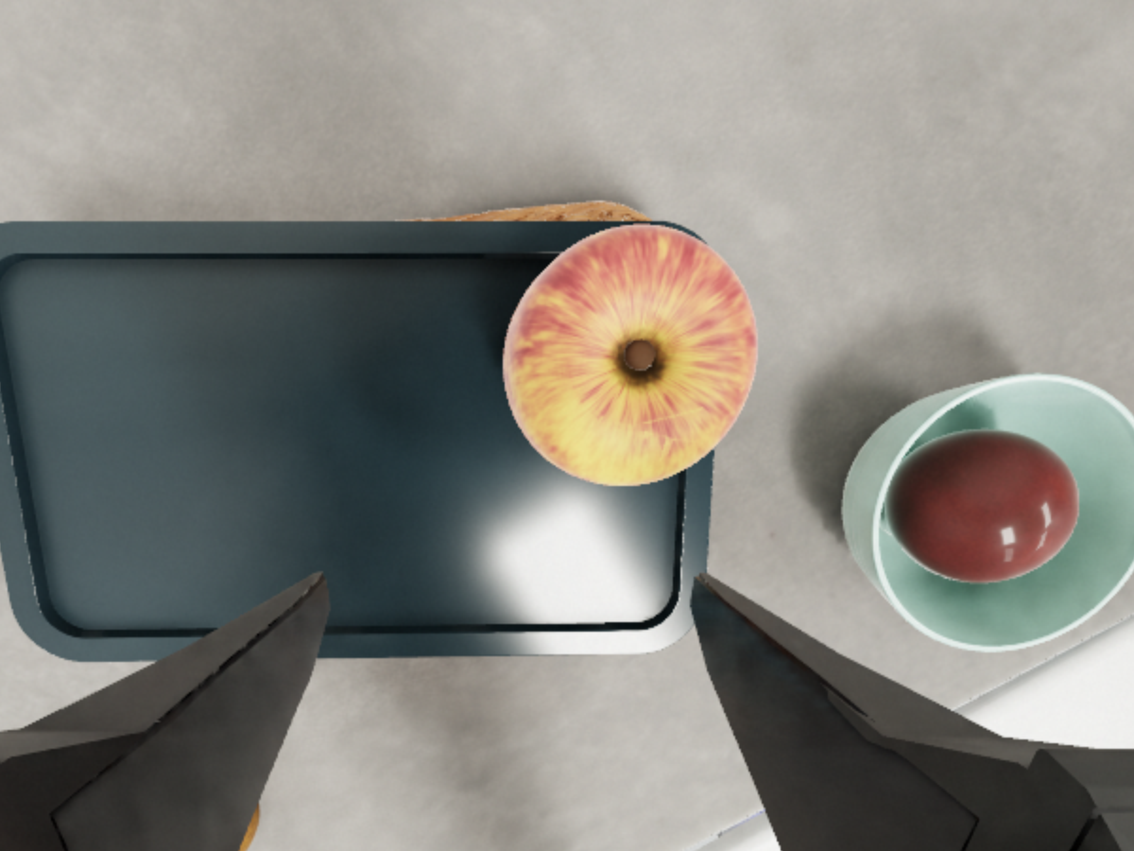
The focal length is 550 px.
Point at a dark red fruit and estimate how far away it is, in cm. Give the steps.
Position in the image: (987, 507)
Edge pixels: (981, 429), (981, 582)
Apparent span = 582 − 429 = 153 px
True span ≈ 6.6 cm
Depth = focal length × true span / apparent span = 550 × 6.6 / 153 = 23.7 cm
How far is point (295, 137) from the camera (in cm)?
25.3
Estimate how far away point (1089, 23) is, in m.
0.251
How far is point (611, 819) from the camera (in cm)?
32.1
